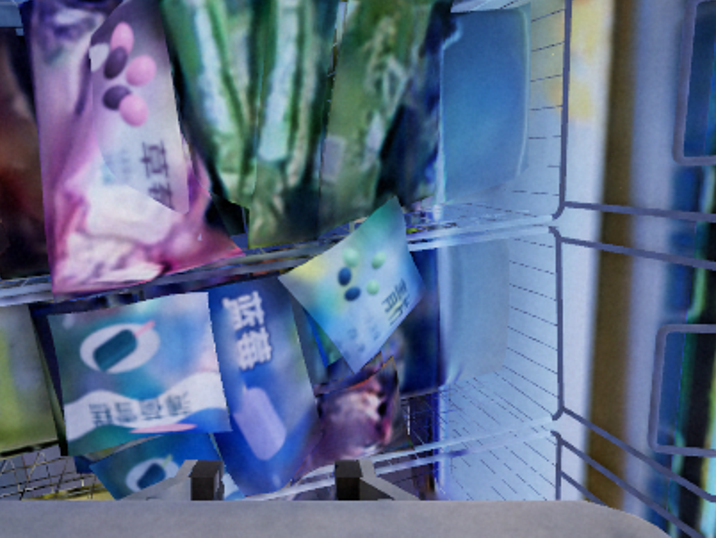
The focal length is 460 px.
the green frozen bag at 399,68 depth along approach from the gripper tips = 138 mm.
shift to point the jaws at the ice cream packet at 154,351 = 83 mm to the left, 29 mm up.
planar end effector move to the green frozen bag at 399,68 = 73 mm to the right, 219 mm up.
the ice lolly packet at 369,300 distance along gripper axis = 132 mm.
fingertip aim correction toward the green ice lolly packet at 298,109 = 3 mm to the right, 185 mm up.
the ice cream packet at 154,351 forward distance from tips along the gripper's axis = 97 mm.
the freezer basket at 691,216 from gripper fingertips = 294 mm.
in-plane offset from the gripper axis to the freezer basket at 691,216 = 250 mm to the right, 112 mm up.
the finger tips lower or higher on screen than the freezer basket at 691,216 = Lower.
